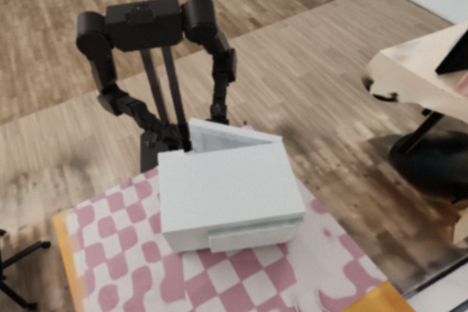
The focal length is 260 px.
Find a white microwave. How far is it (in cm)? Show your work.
Location: (239, 180)
Edge pixels: (159, 187), (296, 181)
Span in pixels = √((296 − 159)² + (187 − 181)²) = 137 px
Actual span ≈ 44.8 cm
Distance = focal length × actual span / span in pixels = 260 × 44.8 / 137 = 85.0 cm
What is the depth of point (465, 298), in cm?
149.2
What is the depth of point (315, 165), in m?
2.052
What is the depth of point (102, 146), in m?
2.291
